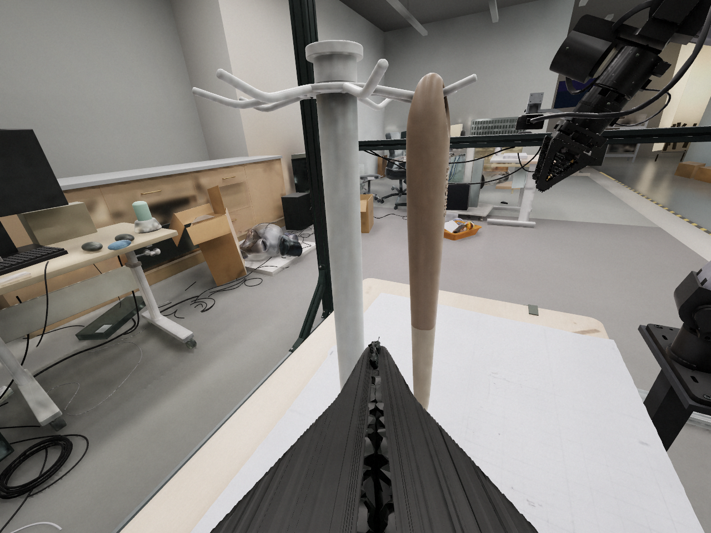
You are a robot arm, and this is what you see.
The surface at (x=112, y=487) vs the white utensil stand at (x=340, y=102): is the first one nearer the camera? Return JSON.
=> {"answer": false}
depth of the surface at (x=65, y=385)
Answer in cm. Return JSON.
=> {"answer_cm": 137.2}
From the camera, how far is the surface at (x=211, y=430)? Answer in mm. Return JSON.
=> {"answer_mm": 1126}
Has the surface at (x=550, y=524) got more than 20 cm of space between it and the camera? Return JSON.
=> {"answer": true}
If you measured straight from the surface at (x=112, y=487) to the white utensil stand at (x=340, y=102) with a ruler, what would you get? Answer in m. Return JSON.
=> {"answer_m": 1.422}
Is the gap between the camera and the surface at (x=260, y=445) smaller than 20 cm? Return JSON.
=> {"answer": false}
